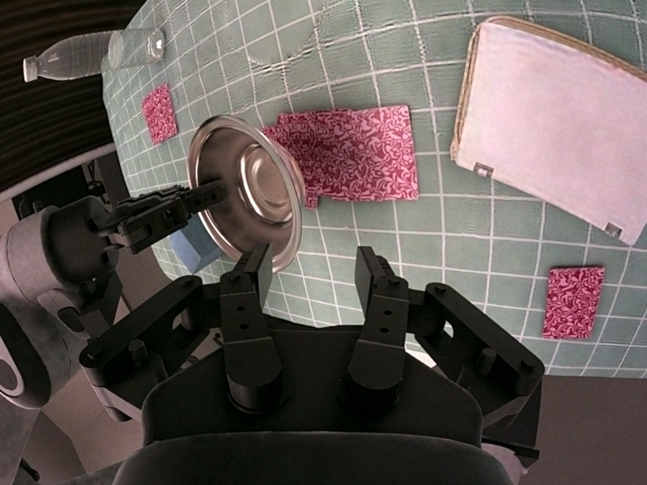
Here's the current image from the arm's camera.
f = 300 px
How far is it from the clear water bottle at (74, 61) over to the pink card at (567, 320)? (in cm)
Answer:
Approximately 64.4 cm.
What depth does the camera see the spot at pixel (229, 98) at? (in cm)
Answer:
Roughly 32.4 cm.
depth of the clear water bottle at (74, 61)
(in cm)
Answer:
Depth: 23.1 cm.
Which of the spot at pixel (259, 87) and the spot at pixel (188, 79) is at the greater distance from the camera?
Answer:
My answer is the spot at pixel (188, 79).
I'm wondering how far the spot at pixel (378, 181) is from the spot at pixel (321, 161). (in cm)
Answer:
My estimate is 6.2 cm.
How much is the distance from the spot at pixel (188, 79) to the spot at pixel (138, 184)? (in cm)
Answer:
Roughly 34.0 cm.
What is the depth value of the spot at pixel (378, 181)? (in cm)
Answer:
About 27.2 cm from the camera.
